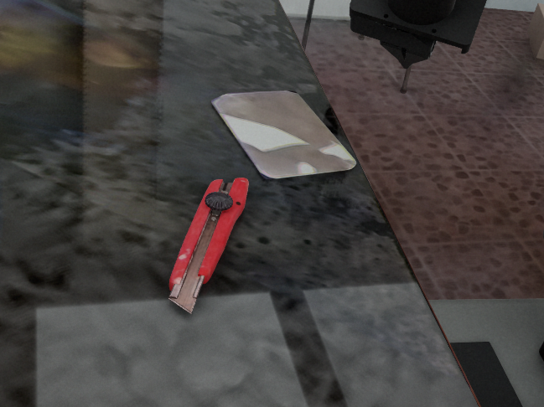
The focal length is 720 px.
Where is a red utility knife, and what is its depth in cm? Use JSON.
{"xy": [203, 241], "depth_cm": 54.8}
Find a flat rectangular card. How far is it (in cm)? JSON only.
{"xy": [260, 116], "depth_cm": 72.8}
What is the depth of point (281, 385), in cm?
46.5
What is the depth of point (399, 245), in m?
0.608
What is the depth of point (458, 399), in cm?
48.5
